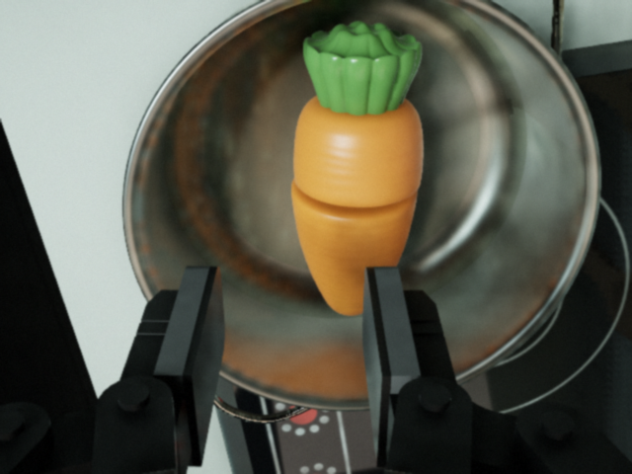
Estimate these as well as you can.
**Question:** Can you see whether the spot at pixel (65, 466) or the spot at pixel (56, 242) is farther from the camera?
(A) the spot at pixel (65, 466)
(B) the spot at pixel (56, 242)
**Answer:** (B)

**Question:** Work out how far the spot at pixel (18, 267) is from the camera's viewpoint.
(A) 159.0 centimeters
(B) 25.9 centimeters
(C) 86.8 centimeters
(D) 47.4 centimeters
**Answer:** (C)

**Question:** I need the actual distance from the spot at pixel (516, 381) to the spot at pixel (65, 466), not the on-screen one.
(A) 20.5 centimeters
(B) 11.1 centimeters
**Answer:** (A)

